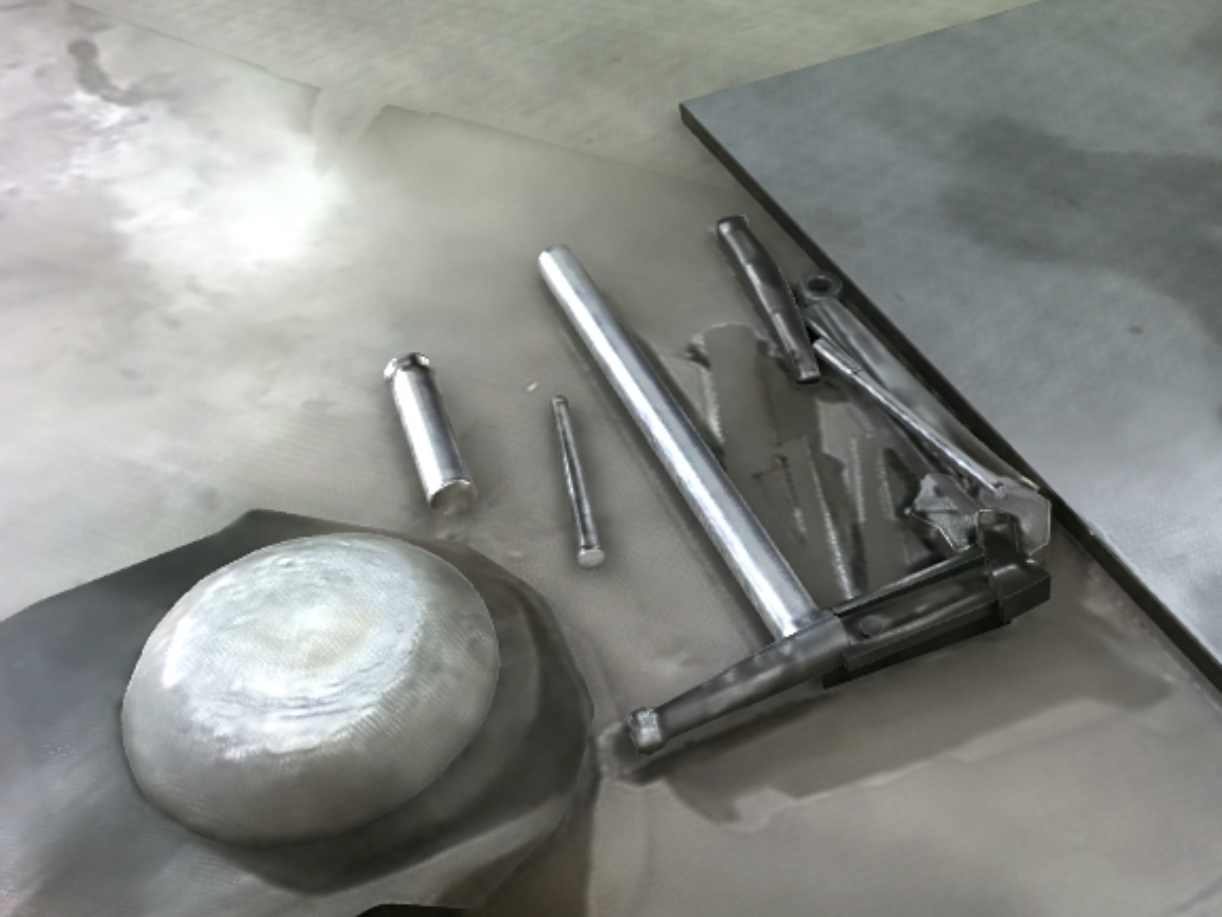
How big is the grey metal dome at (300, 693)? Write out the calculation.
Actual span ≈ 16.4 cm
Opposite edges: (135, 776), (483, 602)
Span in the image = √((483 − 135)² + (776 − 602)²) = 389 px
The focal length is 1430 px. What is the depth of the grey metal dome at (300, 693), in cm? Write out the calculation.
Distance = focal length × actual span ÷ span in the image = 1430 × 16.4 ÷ 389 = 60.3 cm
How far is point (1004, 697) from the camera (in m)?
0.659
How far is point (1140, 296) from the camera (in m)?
0.834
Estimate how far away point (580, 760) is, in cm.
62.8
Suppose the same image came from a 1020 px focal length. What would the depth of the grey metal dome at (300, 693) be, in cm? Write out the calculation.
Distance = focal length × actual span ÷ span in the image = 1020 × 16.4 ÷ 389 = 43.0 cm
